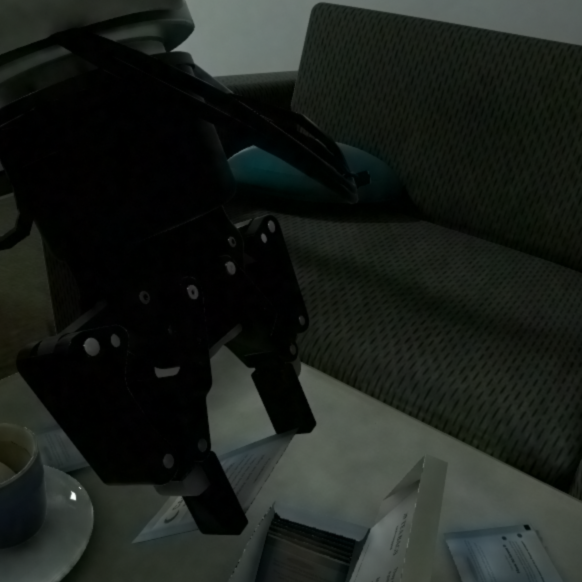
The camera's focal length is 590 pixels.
At what distance from the camera does point [465, 191] appear?
Answer:
106.3 centimeters
Please report the distance between the lens and the blue cup seen at [9, 520].
Answer:
38.2 centimeters
Calculate the distance from point [256, 348] to the tea sachet seen at [522, 575].
Answer:
30.0 centimeters
Which sits in front relative to the camera, the tea sachet seen at [522, 575] or point [349, 210]?
Answer:
the tea sachet seen at [522, 575]
